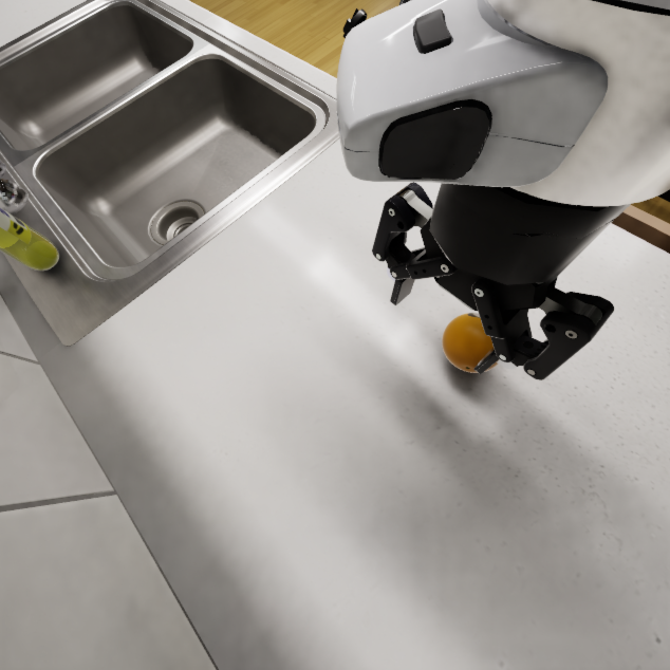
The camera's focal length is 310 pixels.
From where the picture was taken, the dish soap bottle at (45, 255) is about 16.5 inches away.
Comparing how far the point at (78, 462) and the point at (110, 333) are from the camera, the farther is the point at (110, 333).
The straight-line distance between the point at (92, 648) and the dish soap bottle at (45, 255) is 17.6 inches.
The point at (92, 648) lies at roughly 7.9 inches from the camera.
Between the point at (663, 247) and the point at (534, 50), the one lying at greater depth is the point at (663, 247).
In camera coordinates, the point at (628, 12) has a depth of 2.6 inches.
The distance from the camera to the point at (174, 358) is 14.8 inches.
